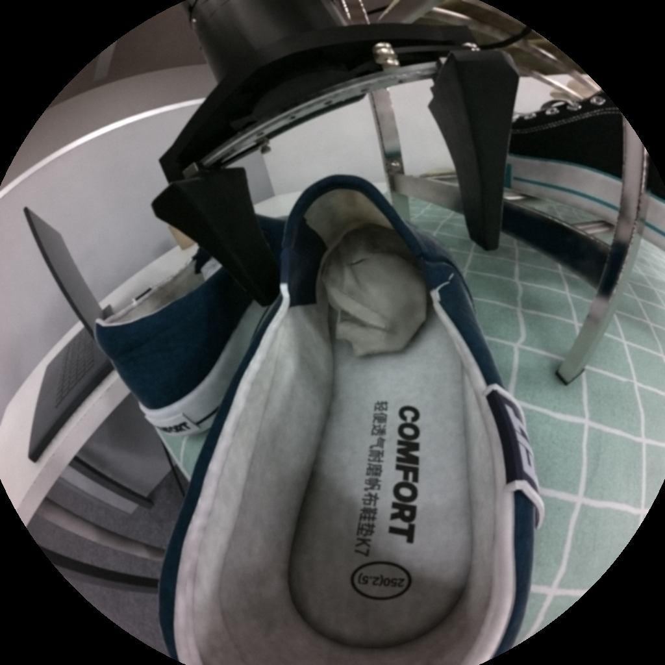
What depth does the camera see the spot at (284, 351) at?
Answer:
Approx. 3.2 in.
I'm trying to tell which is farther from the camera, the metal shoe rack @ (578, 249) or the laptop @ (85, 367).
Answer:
The laptop.
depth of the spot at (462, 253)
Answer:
Approx. 8.3 in.
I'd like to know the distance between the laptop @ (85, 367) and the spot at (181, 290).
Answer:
Approx. 9.7 in.
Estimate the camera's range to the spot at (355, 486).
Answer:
Approx. 2.7 in.
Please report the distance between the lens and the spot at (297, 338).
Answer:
Approx. 3.5 in.
